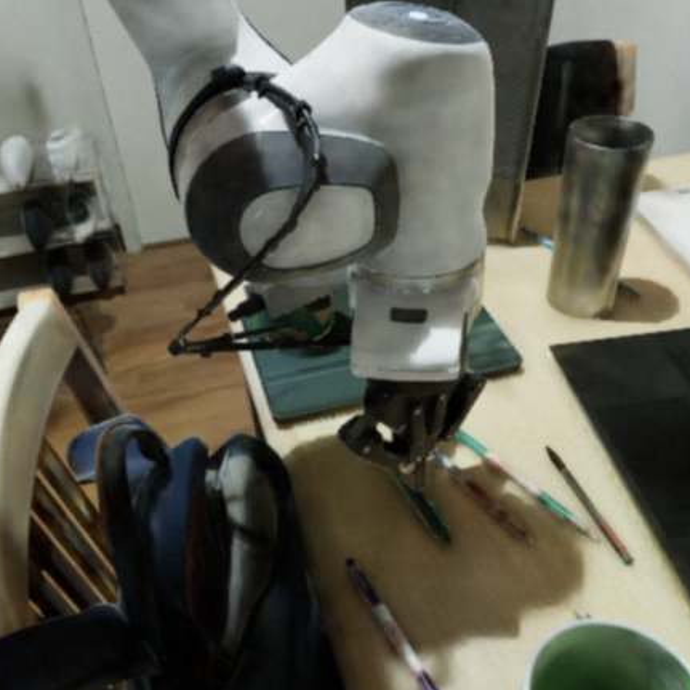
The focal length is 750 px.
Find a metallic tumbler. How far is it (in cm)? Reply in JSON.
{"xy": [618, 159], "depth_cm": 68.5}
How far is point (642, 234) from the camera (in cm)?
94.3
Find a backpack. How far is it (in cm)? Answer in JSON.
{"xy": [200, 615], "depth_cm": 52.2}
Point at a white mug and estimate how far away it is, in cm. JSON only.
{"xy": [623, 689], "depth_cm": 39.6}
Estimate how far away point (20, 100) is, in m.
2.066
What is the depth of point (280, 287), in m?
0.508
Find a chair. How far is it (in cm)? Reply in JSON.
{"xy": [13, 484], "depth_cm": 55.6}
